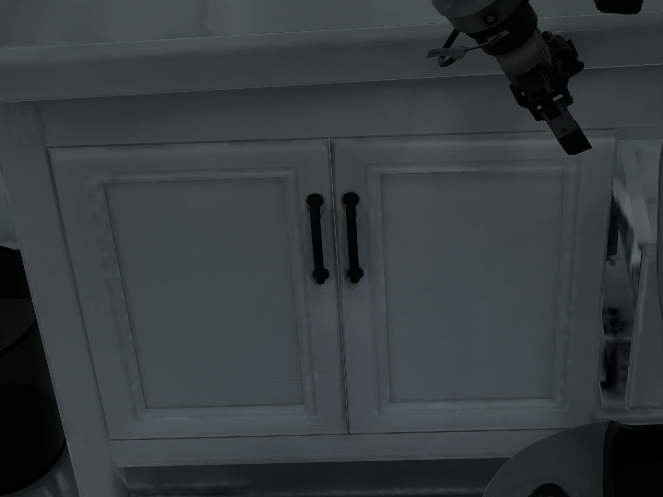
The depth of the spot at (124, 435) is 1.97 m.
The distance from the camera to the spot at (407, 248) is 1.77 m.
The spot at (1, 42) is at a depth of 1.59 m.
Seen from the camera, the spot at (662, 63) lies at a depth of 1.57 m.
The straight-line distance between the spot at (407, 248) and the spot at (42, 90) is 0.44 m.
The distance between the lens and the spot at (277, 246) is 1.77 m.
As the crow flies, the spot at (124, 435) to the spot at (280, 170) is 0.46 m.
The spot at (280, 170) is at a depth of 1.69 m.
